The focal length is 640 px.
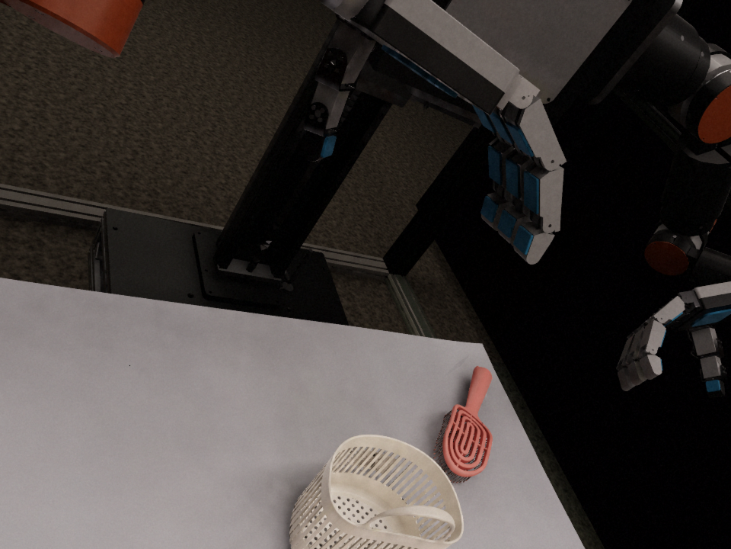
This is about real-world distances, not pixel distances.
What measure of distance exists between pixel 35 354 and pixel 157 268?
2.034ft

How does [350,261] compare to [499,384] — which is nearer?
[499,384]

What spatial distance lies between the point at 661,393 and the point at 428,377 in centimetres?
113.2

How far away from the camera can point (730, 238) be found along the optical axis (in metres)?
1.69

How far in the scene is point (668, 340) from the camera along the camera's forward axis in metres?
1.81

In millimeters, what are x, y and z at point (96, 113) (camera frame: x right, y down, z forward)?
(-897, -538, 2191)

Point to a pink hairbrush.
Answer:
(457,454)

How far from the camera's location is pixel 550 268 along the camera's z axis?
85.80 inches

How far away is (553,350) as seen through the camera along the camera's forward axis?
212.6 centimetres

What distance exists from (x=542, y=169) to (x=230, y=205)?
181.5 centimetres

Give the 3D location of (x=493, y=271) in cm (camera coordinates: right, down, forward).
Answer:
(48.1, -1.3, 239.1)

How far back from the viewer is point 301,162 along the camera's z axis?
3.945 ft

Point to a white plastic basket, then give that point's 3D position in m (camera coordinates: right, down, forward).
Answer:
[397,512], at (0.030, 0.215, 0.580)

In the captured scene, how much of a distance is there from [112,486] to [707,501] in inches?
62.45

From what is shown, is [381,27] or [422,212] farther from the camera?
[422,212]

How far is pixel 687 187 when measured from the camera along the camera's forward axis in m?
1.09

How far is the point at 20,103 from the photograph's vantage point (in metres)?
2.02

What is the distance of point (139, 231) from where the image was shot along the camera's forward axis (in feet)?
4.37

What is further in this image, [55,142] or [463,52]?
[55,142]
